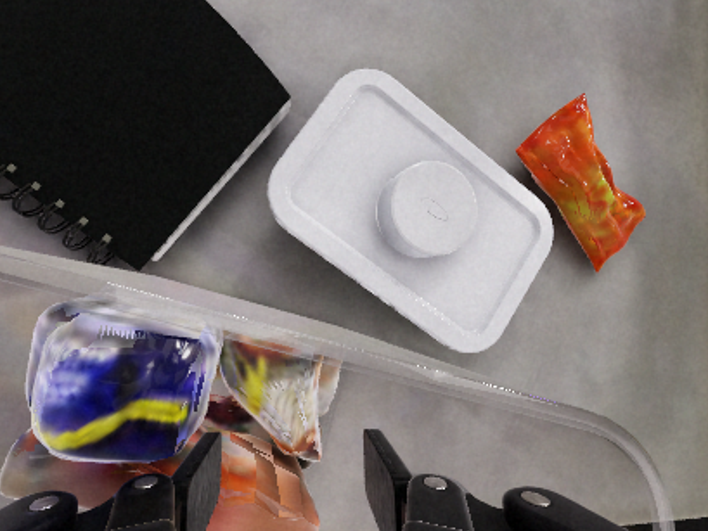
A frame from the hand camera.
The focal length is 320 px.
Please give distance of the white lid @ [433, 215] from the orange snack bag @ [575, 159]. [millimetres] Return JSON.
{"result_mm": 124}
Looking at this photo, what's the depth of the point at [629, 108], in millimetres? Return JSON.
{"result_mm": 298}
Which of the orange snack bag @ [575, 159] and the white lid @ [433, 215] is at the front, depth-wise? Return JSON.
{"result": "white lid"}
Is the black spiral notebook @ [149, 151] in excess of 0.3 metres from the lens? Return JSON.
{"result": false}
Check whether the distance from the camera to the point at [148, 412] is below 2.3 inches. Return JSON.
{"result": false}
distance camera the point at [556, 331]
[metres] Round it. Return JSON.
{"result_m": 0.27}
